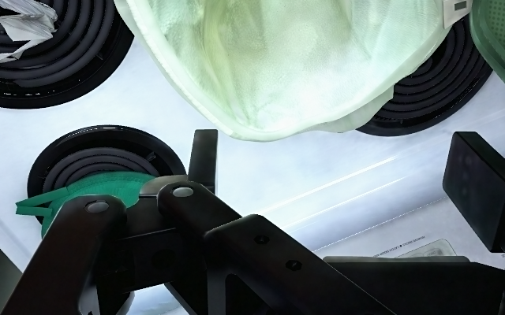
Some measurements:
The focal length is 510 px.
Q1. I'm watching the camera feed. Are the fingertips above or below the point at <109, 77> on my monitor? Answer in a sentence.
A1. The fingertips appear below the point at <109, 77> in the image.

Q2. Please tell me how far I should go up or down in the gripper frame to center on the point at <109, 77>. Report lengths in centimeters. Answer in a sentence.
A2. In gripper coordinates, the vertical correction needed to align with the point at <109, 77> is 9.7 centimetres down.

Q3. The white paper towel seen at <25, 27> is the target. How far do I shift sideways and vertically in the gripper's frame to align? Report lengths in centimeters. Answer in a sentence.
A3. To line the gripper up with the white paper towel seen at <25, 27> in its own frame, it should move 20.8 centimetres left and 2.2 centimetres down.

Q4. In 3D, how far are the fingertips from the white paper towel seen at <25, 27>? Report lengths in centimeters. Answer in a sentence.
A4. The gap is 35.6 centimetres.

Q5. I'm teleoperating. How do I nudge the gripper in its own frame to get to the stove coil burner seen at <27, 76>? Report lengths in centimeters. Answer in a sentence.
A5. Move the gripper 24.5 centimetres left, 8.7 centimetres down and 35.9 centimetres forward.

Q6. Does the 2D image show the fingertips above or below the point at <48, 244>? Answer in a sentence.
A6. In the 2D image, the fingertips are above the point at <48, 244>.

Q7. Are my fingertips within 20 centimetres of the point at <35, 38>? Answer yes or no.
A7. no

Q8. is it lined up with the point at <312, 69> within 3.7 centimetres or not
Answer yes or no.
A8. no

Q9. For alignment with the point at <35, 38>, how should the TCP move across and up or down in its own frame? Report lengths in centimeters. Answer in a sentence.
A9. In the gripper's frame, pointing the fingers straight at the point at <35, 38> calls for a shift of 19.4 centimetres left and 2.5 centimetres down.

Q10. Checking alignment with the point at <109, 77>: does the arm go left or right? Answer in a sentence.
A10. The answer is left.

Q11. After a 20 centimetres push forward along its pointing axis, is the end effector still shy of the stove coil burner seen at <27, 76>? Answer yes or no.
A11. yes

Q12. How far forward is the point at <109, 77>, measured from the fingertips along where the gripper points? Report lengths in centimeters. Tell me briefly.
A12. Estimated 38.4 centimetres.

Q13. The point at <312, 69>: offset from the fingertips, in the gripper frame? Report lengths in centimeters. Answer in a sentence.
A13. Measured from the fingertips in the gripper's frame, the point at <312, 69> lies 3.1 centimetres right, 4.6 centimetres down and 23.8 centimetres forward.

